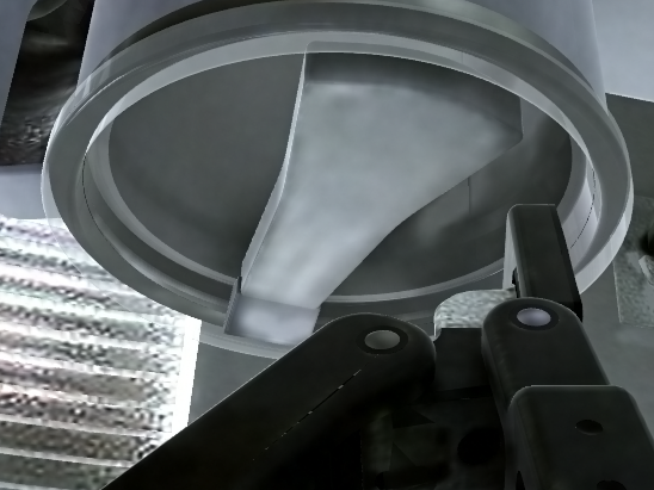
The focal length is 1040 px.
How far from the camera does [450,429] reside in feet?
0.393

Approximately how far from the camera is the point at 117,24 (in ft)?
0.496

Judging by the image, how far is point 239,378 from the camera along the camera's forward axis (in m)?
0.643

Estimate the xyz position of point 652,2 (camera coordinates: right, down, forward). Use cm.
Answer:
(8.2, -6.1, 26.0)

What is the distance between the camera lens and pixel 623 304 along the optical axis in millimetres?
733

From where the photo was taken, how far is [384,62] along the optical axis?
0.141m

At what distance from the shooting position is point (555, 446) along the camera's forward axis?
0.092 meters

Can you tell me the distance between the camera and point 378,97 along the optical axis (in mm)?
140

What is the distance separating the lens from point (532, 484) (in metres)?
0.091

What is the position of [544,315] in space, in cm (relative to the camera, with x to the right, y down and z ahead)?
(2.6, 0.8, 12.3)

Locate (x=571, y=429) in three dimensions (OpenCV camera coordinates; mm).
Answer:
(22, 17, 94)

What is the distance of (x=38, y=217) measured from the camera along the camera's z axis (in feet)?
0.626
